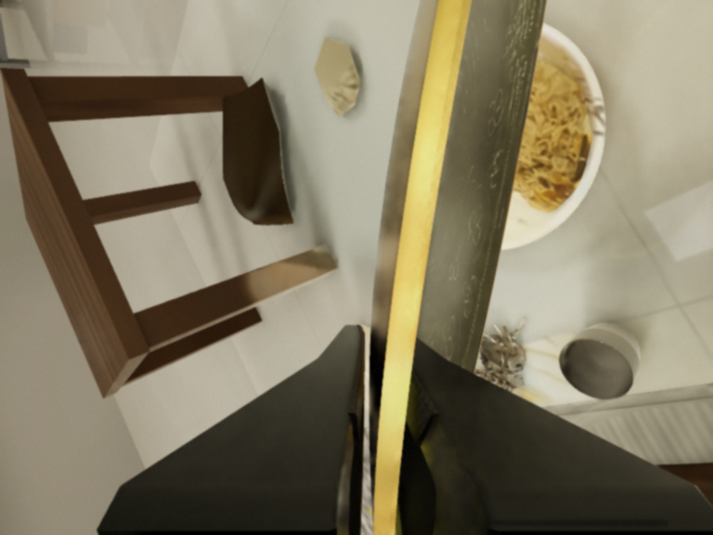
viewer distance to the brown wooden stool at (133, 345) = 483 mm.
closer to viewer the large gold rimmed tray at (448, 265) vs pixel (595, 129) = The large gold rimmed tray at (448, 265).
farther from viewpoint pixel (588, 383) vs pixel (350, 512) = Pixel (588, 383).
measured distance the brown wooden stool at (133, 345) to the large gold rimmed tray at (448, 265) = 411 mm.
